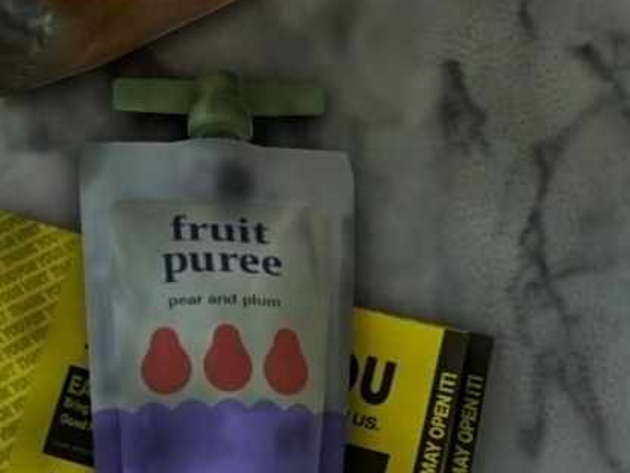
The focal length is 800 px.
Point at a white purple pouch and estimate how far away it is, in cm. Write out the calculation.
Location: (176, 341)
Opposite edges: (86, 322), (352, 319)
Span in pixels = sqrt((352 - 86)**2 + (322 - 319)**2) = 266 px
True span ~ 7.8 cm
Distance = focal length * true span / span in pixels = 800 * 7.8 / 266 = 23.5 cm
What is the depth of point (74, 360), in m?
0.24
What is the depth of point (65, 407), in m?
0.24
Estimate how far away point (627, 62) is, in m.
0.26
